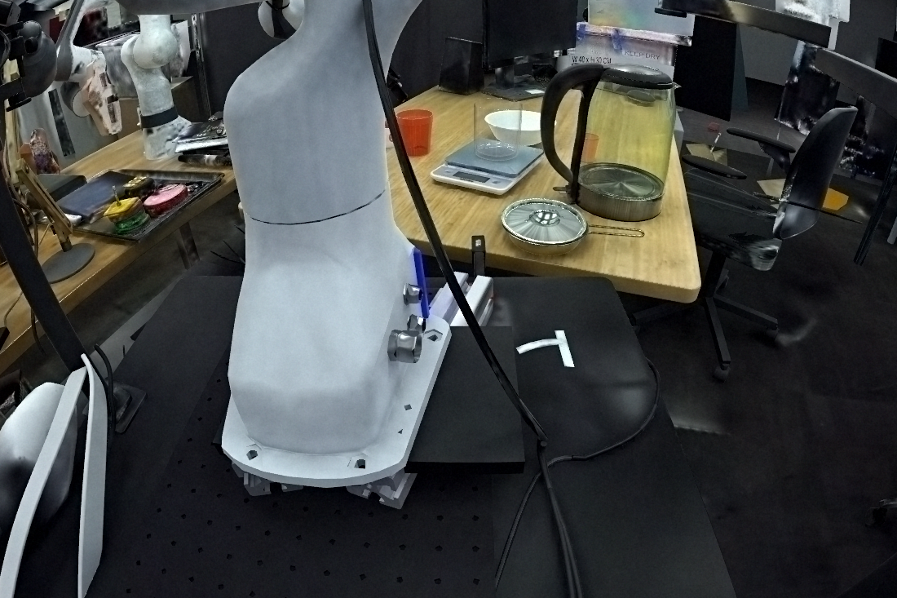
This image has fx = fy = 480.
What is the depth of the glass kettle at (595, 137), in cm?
74.3
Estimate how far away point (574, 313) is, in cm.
53.7
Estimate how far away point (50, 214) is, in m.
0.660
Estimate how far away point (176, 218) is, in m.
0.894
